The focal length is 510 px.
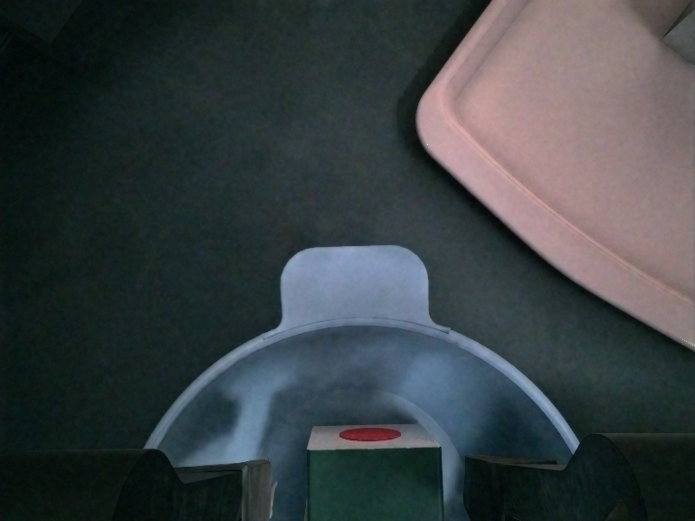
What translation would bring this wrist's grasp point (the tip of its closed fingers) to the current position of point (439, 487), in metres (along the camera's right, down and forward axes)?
(0.018, 0.001, 0.001)

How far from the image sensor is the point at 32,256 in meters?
0.182

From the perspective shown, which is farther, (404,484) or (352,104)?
(352,104)

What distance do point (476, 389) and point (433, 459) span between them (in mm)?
28

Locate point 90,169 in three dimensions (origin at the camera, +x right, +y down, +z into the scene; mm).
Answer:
(-93, -33, 186)

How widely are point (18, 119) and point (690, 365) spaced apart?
256 millimetres

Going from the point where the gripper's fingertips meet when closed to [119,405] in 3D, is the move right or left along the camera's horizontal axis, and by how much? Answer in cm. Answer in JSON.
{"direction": "left", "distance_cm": 8.4}

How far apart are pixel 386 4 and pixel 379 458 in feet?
0.528

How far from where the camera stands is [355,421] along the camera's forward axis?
0.172m

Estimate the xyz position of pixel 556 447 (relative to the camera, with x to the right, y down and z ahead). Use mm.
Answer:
(53, 47, 131)

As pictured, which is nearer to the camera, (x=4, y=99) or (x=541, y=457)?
(x=541, y=457)

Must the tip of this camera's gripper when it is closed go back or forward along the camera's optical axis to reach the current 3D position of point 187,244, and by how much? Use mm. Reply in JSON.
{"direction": "forward", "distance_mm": 50}

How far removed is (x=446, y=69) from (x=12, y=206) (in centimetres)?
16.2

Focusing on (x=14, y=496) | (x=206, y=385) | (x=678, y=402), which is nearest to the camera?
(x=14, y=496)

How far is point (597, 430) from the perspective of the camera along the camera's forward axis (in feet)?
0.575

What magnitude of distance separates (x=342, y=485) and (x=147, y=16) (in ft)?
0.585

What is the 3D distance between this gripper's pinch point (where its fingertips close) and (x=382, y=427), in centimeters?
3.4

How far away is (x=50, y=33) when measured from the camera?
158mm

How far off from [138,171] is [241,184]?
0.124 feet

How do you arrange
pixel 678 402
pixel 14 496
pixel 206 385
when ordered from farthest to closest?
pixel 678 402, pixel 206 385, pixel 14 496

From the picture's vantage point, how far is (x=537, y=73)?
189 mm

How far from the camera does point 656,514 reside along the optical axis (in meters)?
0.059

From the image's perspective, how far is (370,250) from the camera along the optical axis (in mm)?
130

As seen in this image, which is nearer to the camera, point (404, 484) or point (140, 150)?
point (404, 484)

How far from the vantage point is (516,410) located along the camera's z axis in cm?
14.3

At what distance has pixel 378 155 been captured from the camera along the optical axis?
187mm

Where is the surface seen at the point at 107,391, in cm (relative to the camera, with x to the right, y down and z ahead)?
(-8.2, 4.5, 17.6)
